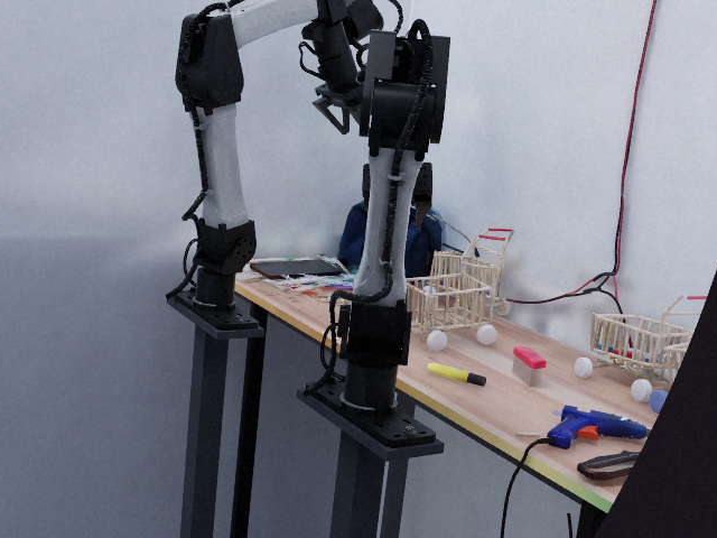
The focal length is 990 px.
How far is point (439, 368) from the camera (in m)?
1.407
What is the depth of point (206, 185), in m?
1.534
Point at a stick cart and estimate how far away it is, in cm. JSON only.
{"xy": [415, 297], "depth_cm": 156.0}
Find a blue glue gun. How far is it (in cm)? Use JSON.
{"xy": [575, 426], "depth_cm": 120.5}
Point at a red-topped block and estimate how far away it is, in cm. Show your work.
Location: (523, 367)
Edge pixels: (522, 381), (532, 349)
Apparent size = √((532 − 522)² + (381 − 349)²) = 34 px
Physical size ≈ 5.0 cm
Depth = focal length × physical size / apparent size = 990 × 5.0 / 34 = 145.6 cm
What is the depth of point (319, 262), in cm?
198.7
